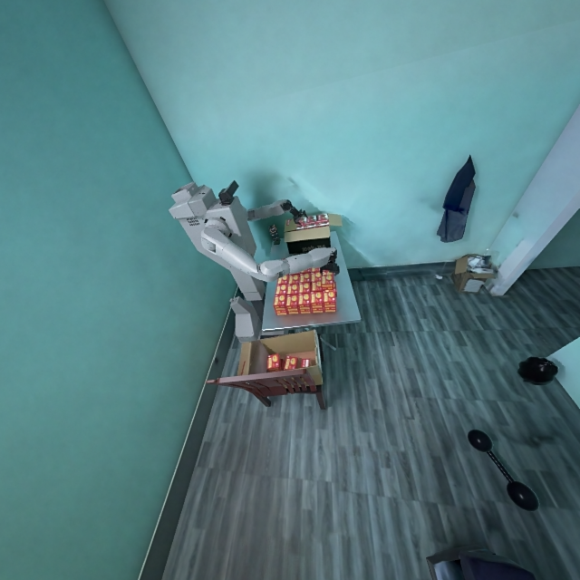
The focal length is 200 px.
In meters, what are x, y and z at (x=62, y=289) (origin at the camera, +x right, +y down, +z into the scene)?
(-1.077, -0.002, 0.967)

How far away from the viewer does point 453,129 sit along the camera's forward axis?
155.9 centimetres

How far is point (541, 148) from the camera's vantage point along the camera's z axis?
5.230 ft

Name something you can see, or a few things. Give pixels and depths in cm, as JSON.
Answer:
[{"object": "cardboard carton", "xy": [311, 241], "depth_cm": 201.5}, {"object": "black rubbish bag", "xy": [532, 372], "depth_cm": 158.1}, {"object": "dark hanging cloth", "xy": [459, 186], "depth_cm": 175.6}, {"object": "chair", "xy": [266, 381], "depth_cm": 124.4}, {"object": "black double-ended rod", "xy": [529, 503], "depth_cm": 120.0}]

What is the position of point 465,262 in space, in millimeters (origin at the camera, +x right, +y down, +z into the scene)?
(1946, -307, 2271)

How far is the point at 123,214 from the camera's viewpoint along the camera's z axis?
1292mm

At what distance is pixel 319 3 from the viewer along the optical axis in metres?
1.202

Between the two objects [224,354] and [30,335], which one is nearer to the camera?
[30,335]

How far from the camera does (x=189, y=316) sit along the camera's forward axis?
1.827 m

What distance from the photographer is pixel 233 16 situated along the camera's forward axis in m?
1.267

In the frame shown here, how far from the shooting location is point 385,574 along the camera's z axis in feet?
3.970

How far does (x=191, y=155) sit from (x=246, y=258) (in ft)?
4.615

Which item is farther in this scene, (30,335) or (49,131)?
(49,131)

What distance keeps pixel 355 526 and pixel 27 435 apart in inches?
73.26

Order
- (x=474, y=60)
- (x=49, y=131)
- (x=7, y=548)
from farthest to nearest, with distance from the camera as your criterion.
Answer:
(x=474, y=60), (x=49, y=131), (x=7, y=548)

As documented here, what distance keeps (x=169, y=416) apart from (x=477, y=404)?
242.4 cm

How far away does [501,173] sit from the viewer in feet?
5.713

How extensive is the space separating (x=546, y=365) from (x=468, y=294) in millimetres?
987
